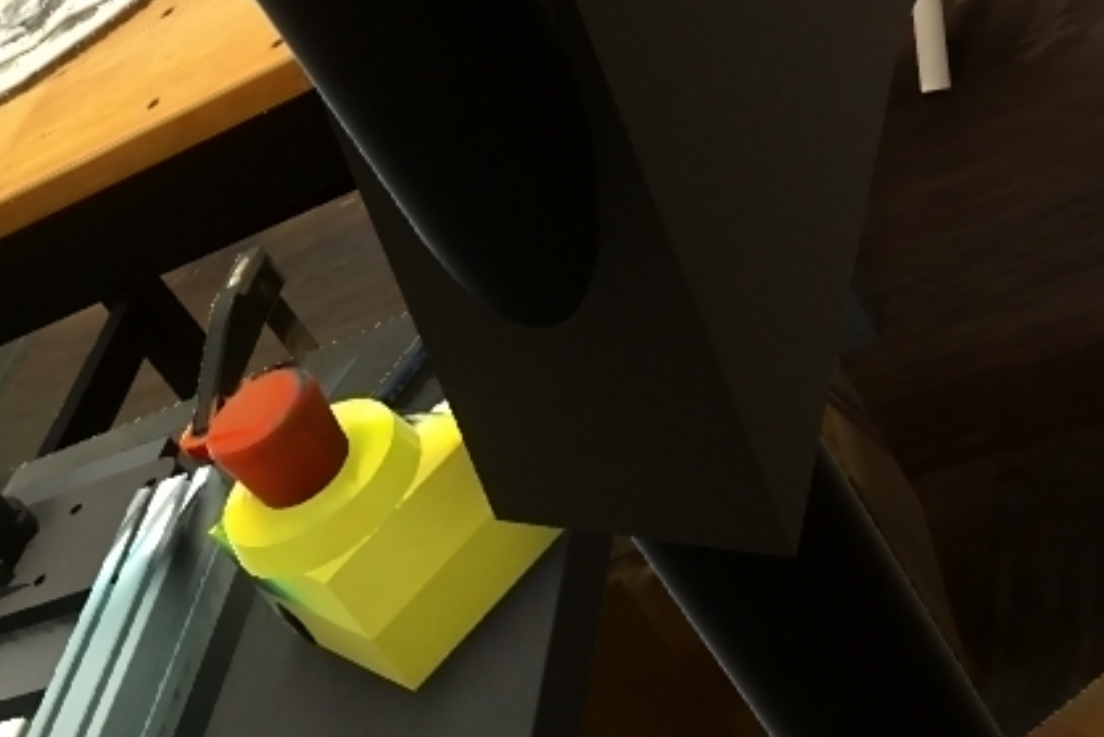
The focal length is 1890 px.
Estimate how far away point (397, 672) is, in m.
0.600
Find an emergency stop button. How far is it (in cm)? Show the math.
Pixel: (392, 540)
Opposite edges: (240, 389), (475, 624)
Size in the image = sqrt((475 - 240)^2 + (624 - 389)^2) = 332 px
True size ≈ 10.7 cm
Depth = focal length * true size / size in the image = 1890 * 10.7 / 332 = 60.9 cm
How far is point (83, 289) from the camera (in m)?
1.085
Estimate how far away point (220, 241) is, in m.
1.039
